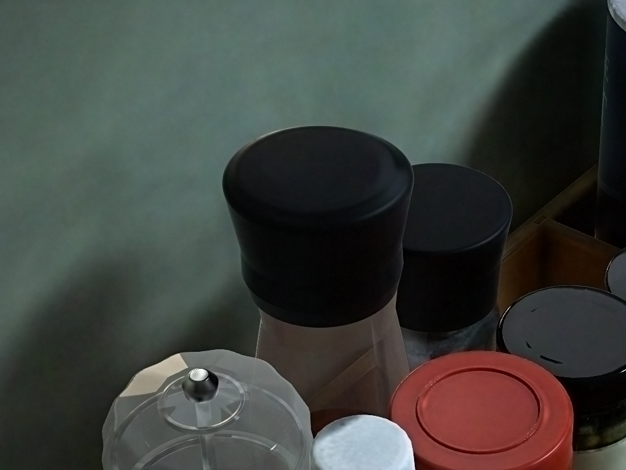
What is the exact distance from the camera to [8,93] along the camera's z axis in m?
0.51

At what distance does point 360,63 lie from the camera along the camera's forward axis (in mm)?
614

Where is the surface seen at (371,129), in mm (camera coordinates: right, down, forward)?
(21, -39, 634)

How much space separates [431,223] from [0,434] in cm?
15.8

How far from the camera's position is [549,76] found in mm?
699

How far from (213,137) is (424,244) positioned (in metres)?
0.08

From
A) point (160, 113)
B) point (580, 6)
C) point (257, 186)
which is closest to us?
point (257, 186)

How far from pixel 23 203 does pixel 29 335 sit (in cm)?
5.0

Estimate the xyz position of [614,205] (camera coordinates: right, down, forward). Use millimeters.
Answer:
(120, -12, 688)

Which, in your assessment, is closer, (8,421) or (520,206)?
(8,421)

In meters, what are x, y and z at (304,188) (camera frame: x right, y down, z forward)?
(-0.003, -0.013, 0.503)

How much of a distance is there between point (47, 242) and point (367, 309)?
0.11 m

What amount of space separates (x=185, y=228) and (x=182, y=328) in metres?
0.04

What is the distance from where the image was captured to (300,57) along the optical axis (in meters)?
0.59

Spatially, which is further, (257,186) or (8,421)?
(8,421)

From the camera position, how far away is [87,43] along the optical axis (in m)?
0.52

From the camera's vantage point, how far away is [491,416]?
1.668 feet

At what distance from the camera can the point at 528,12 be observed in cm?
67.1

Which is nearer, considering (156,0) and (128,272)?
(156,0)

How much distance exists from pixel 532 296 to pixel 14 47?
185 millimetres

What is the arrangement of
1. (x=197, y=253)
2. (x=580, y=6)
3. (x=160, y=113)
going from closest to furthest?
(x=160, y=113)
(x=197, y=253)
(x=580, y=6)

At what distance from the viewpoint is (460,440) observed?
1.643 feet

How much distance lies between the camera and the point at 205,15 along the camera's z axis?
551mm
